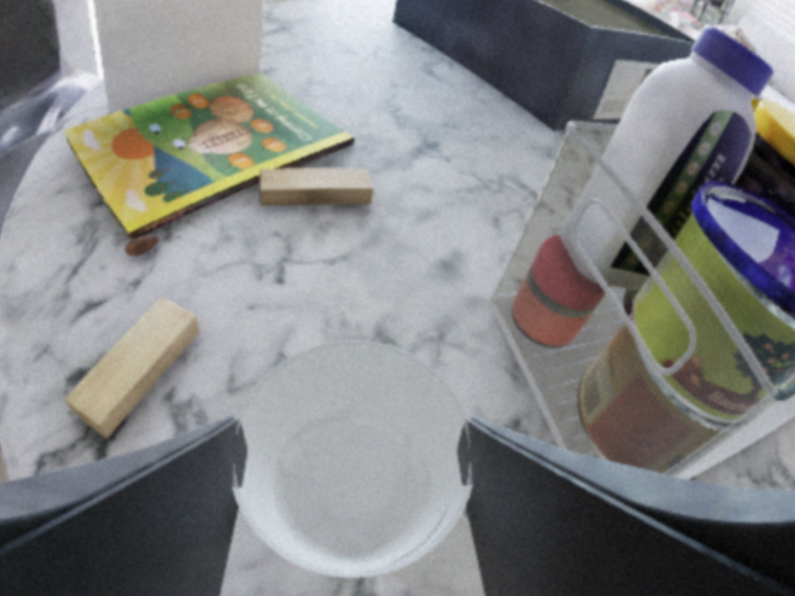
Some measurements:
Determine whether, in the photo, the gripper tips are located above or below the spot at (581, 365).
Below.
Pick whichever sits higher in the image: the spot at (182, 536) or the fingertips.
The fingertips.
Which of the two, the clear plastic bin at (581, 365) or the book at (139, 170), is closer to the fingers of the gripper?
The clear plastic bin.
